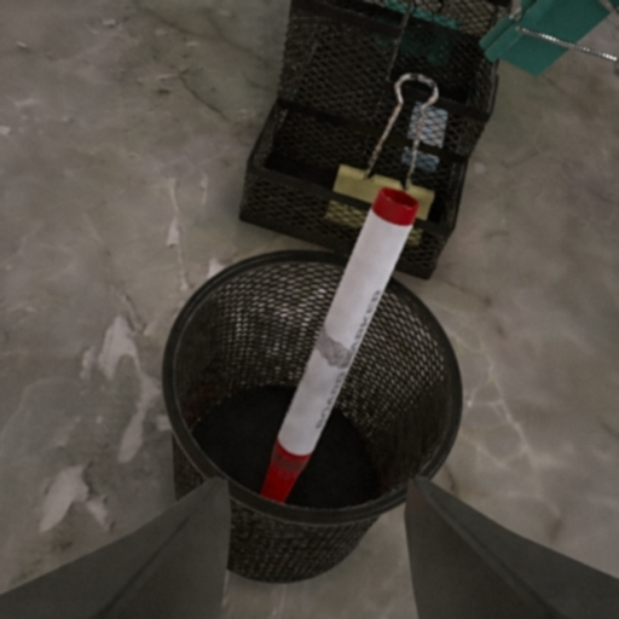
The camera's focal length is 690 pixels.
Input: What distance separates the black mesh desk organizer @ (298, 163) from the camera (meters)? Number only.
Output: 0.378
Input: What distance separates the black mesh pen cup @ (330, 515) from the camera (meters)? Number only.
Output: 0.180
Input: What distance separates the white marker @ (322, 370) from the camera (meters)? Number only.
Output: 0.229
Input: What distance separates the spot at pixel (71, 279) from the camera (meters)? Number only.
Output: 0.319
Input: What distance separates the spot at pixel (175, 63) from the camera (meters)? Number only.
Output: 0.411
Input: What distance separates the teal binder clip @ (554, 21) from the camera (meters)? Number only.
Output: 0.221
